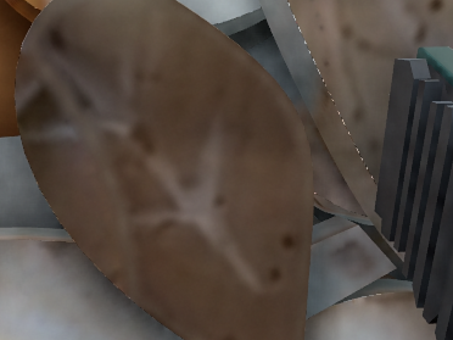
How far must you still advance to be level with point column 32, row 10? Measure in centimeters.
About 2.3 centimeters, forward only.
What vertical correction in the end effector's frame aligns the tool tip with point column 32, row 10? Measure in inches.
Go 0.5 inches up.
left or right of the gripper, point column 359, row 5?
Right, that's it.
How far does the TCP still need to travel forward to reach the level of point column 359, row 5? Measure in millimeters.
About 20 millimeters, forward only.
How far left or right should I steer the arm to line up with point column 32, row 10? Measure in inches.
Close to 1.0 inches to the left.
